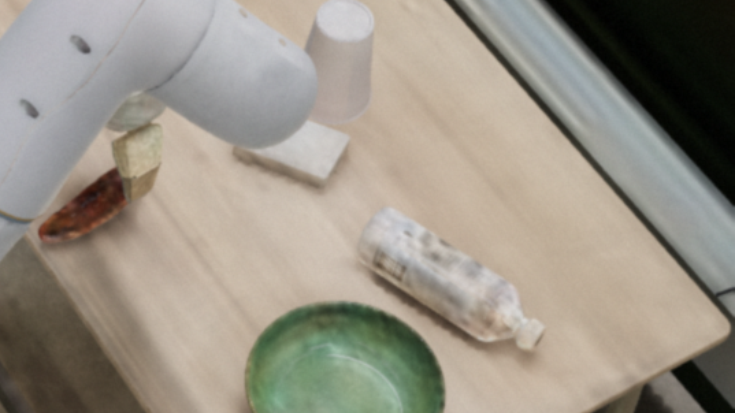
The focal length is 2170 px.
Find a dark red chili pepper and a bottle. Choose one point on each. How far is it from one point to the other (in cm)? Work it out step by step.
Dark red chili pepper: at (60, 226), depth ≈ 226.5 cm
Bottle: at (486, 304), depth ≈ 222.6 cm
Offset across the image ≈ 44.9 cm
Depth offset = 226.5 - 222.6 = 3.9 cm
Straight-line distance = √(offset across the image² + depth offset²) = √(44.9² + 3.9²) = 45.1 cm
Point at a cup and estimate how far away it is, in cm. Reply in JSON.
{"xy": [349, 69], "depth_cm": 236.2}
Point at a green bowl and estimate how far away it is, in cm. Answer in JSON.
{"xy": [312, 406], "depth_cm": 218.3}
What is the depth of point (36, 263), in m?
2.810
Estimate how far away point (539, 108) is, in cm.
247.1
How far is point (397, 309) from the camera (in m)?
2.283
